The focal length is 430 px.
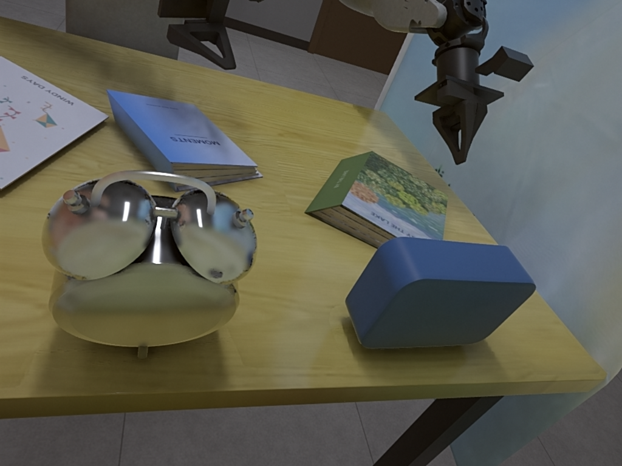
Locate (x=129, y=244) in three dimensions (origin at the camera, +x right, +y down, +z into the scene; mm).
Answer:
(-89, 6, 210)

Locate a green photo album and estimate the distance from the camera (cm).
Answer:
[373,204], 51.2 cm

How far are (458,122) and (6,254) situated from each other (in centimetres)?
53.8

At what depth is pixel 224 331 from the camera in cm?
33.9

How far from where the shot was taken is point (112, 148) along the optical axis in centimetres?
47.6

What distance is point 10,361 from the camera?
0.879 feet

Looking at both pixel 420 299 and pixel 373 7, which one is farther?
pixel 373 7

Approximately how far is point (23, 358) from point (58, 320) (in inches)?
2.15

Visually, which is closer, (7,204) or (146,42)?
(7,204)

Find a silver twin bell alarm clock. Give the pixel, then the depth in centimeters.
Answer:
(161, 280), 22.7 centimeters

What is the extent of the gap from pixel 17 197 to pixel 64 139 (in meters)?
0.094

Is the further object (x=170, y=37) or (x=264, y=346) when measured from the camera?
(x=170, y=37)

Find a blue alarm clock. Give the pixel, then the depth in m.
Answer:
[426, 284], 0.311 m

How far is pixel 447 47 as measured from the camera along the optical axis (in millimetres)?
587

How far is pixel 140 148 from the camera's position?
1.598 feet

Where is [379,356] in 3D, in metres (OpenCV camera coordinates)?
(0.060, 0.108, 0.373)

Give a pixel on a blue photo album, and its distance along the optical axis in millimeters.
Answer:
[144,122], 466 millimeters

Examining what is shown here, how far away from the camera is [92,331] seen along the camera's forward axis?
260 millimetres

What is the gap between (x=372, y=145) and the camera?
2.391 ft

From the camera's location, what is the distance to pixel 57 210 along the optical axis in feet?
0.707
